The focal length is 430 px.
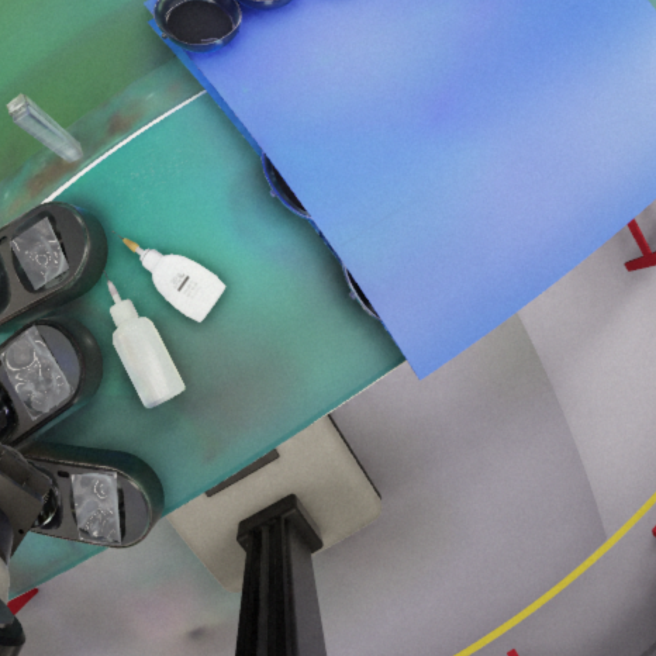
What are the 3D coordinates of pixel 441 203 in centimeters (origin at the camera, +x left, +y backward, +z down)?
(-10.5, -37.8, -11.3)

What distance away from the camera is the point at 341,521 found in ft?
3.189

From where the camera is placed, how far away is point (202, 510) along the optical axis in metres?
0.929

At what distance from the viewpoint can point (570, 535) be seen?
129.4 centimetres

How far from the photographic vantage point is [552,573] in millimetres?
1294

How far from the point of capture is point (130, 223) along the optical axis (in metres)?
0.370

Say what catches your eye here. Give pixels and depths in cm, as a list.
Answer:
- blue tray (468, 85): 37.8 cm
- black holder (72, 259): 32.6 cm

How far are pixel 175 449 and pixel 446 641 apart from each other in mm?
1463

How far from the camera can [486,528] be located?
4.078ft

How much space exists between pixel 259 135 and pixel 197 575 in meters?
1.253

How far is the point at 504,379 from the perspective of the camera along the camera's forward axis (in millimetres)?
1226

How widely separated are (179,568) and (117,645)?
474 millimetres

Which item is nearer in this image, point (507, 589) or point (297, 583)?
point (297, 583)

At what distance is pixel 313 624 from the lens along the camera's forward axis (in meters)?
0.577

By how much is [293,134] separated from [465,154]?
0.163 metres

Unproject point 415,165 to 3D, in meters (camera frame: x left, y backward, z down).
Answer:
(-0.083, -0.374, -0.148)

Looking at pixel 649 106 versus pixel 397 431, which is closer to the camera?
pixel 649 106

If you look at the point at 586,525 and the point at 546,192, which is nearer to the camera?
the point at 546,192
